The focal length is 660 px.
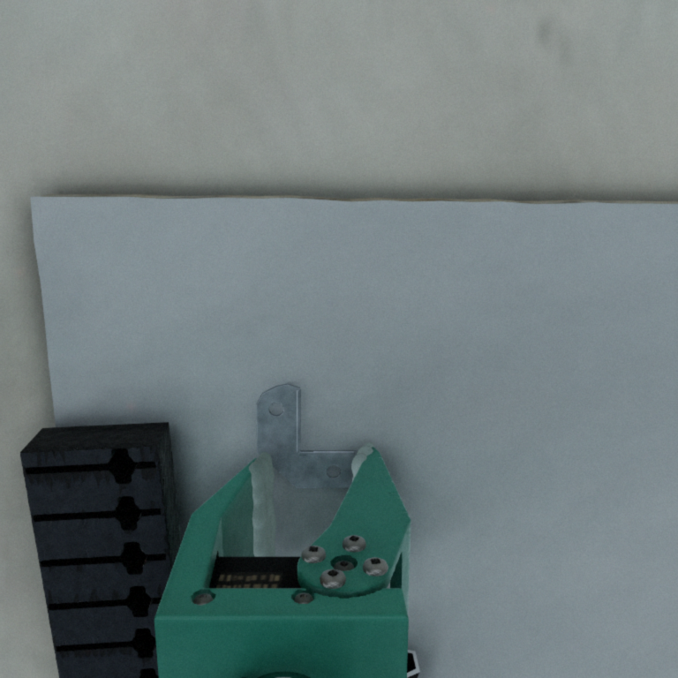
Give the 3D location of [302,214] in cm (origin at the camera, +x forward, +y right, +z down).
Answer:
(18.5, -1.0, -3.5)

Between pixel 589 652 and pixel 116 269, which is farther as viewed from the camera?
pixel 589 652

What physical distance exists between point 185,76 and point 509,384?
132mm

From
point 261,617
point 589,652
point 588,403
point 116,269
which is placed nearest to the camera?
point 261,617

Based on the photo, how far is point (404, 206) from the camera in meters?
0.186

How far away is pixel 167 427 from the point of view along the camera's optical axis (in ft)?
0.642

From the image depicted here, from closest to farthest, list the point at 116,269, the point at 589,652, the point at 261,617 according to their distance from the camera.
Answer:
the point at 261,617 → the point at 116,269 → the point at 589,652

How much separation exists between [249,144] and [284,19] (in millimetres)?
35

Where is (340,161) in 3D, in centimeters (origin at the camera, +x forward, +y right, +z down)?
(19.7, 0.0, -5.3)

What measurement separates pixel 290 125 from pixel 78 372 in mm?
96

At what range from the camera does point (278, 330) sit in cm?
19.4

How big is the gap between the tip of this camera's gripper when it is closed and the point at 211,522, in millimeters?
58

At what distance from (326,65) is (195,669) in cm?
15.7

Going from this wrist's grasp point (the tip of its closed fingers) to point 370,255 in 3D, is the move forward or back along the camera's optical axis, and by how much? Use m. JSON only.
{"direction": "back", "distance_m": 0.019}

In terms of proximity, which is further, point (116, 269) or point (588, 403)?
point (588, 403)

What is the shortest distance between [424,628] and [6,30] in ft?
0.740

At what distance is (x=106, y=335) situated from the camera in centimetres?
19.1

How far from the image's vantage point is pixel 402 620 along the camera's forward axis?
0.410 ft

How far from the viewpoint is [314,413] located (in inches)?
7.94

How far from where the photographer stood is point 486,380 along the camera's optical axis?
0.663 ft

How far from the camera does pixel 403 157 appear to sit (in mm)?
197

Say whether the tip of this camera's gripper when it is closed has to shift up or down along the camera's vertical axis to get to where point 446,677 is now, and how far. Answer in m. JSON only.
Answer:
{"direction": "down", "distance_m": 0.068}

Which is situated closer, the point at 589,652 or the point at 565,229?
the point at 565,229

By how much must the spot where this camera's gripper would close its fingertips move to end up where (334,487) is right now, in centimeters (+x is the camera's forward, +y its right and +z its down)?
(0.0, 0.2, -0.5)

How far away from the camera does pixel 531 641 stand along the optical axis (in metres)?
0.231

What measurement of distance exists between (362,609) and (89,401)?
0.362ft

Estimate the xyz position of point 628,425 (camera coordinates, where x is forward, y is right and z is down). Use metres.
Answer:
(0.210, 0.092, 0.028)
